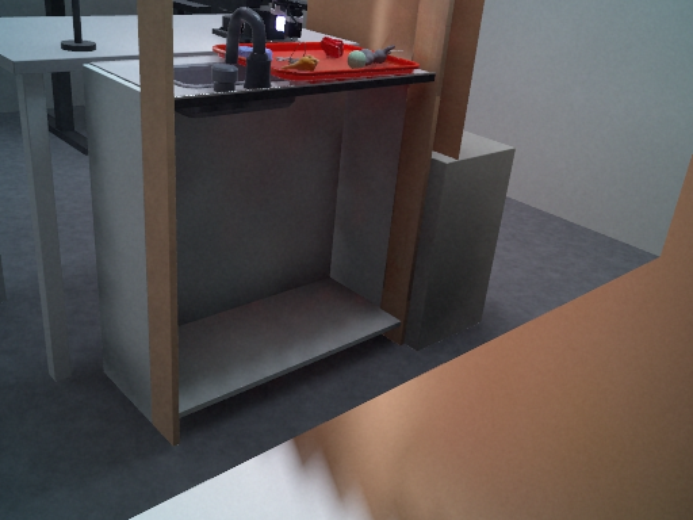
**As seen in the photo, which lies farther from the camera: the surface at x=318, y=164 or the tap knob at x=221, y=73?**
The surface at x=318, y=164.

**Which sits further from the lens, the surface at x=310, y=150 or the surface at x=692, y=58?**
The surface at x=692, y=58.

**Tell me which of the surface at x=297, y=132 and the surface at x=179, y=465 is more distant from the lens.**
The surface at x=297, y=132.

**Which of these is closer to the viewer: the surface at x=134, y=316 or the surface at x=339, y=3?**
The surface at x=134, y=316.

**Measure the straight-line distance from the surface at x=318, y=164 to the surface at x=692, y=58. Round it.**
1.4 meters.

**What's the length of the vector from the tap knob at x=221, y=73 to the surface at x=297, y=132? Round it.**
0.6 meters.

